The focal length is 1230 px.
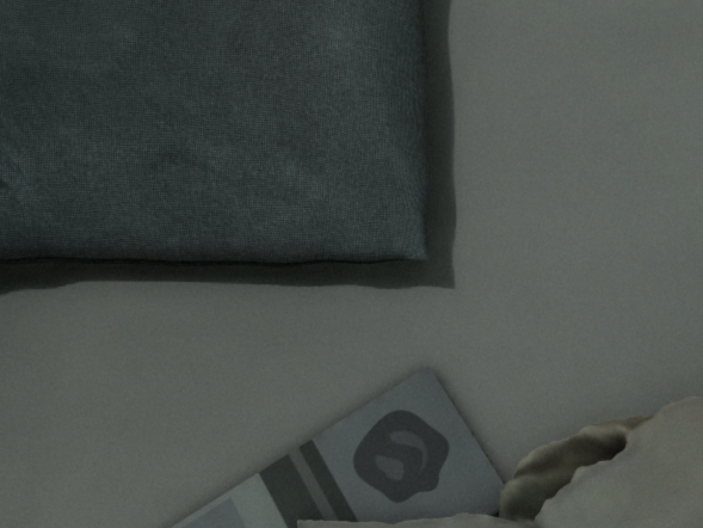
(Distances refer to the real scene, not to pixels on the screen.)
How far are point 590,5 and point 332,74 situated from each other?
9.10 inches

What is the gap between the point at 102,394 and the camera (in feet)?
2.761

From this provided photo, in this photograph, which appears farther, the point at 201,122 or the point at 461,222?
the point at 461,222

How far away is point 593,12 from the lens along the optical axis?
0.906 m

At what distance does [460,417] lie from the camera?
79.1cm

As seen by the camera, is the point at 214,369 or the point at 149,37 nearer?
the point at 149,37

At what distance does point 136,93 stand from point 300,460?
0.256 meters

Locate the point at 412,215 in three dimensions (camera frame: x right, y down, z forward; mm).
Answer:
(40, -32, 802)

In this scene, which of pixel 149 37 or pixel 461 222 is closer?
pixel 149 37

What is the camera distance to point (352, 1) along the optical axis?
2.690ft

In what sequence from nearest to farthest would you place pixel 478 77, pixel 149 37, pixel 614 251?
pixel 149 37 → pixel 614 251 → pixel 478 77

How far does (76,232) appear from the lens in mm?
824

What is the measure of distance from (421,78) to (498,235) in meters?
0.121

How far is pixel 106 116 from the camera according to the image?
2.587ft

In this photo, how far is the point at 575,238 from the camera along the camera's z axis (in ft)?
2.770

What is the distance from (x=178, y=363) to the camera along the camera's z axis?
2.772 ft

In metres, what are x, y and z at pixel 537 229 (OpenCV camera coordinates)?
(0.130, -0.024, 0.850)

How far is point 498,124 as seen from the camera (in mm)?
882

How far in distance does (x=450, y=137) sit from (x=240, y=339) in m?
0.209

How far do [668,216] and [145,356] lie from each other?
37.5 centimetres

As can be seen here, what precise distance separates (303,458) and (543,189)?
0.253 meters

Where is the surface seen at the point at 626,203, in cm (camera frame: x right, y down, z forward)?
(19.1, -4.2, 84.9)

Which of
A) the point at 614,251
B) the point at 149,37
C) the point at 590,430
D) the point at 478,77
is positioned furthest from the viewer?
the point at 478,77
